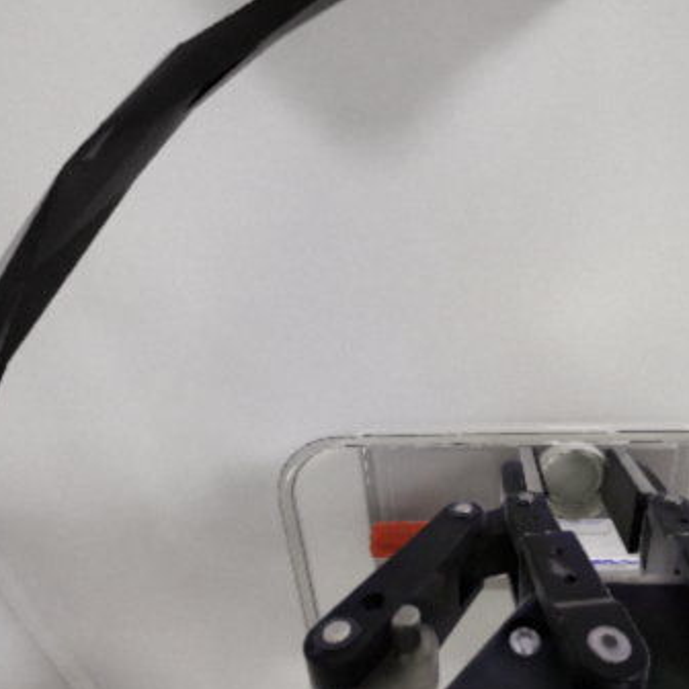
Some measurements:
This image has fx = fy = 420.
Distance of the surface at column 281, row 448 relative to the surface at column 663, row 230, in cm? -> Straight-line distance, the surface at column 663, row 230 to the surface at column 281, row 448: 17.2 cm.
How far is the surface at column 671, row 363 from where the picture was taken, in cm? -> The z-distance from the camera to the surface at column 671, row 363 is 13.4 cm.
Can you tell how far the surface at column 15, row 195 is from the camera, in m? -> The range from the camera to the surface at column 15, row 195 is 0.207 m.
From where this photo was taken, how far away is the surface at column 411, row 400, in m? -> The estimated depth of the surface at column 411, row 400 from the camera is 0.170 m.
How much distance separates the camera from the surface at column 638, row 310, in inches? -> The surface at column 638, row 310 lies at roughly 5.4 in from the camera.
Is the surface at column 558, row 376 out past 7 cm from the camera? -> yes
